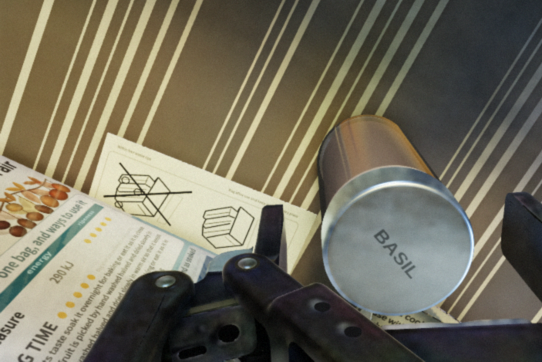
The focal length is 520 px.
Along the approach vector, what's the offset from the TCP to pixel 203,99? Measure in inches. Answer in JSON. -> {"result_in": 2.7}
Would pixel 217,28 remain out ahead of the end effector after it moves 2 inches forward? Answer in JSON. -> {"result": true}
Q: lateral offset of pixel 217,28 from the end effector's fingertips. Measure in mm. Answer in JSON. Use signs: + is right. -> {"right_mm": -64}
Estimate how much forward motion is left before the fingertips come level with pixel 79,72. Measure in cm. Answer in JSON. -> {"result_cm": 6.9}
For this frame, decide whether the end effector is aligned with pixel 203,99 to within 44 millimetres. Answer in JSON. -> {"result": false}
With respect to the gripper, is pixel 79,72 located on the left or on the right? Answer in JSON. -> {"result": "left"}
